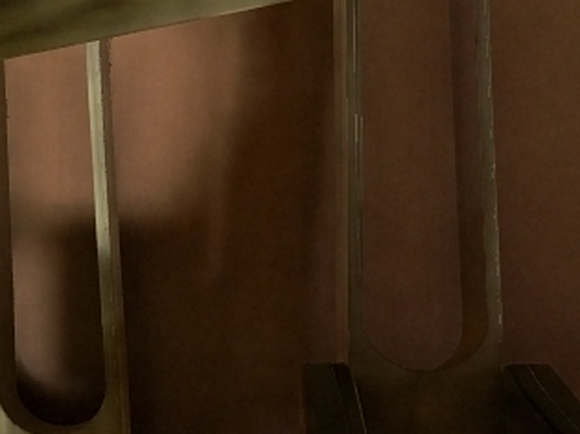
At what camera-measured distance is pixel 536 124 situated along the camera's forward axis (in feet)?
0.705

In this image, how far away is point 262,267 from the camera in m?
0.209

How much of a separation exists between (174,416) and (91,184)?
0.049 metres

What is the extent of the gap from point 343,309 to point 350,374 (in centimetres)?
1.4

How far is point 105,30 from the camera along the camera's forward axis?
0.218ft

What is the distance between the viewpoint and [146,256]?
0.207 meters

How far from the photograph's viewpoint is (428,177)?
21.2 cm

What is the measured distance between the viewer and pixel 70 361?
204 mm

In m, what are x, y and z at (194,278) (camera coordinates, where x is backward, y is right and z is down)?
(-0.207, -0.019, 0.012)

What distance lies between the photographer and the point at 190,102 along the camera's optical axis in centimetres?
21.1

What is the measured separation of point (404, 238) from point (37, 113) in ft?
0.256

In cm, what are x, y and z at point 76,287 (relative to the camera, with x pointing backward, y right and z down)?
(-20.6, -4.3, 1.4)

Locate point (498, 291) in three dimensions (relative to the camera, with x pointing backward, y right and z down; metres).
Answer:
(-0.166, 0.033, 0.012)

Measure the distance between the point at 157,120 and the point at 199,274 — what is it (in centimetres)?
3.2

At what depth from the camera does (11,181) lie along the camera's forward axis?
0.207m

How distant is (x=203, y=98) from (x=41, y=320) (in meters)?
0.055

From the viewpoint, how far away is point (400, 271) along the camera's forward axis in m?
0.210
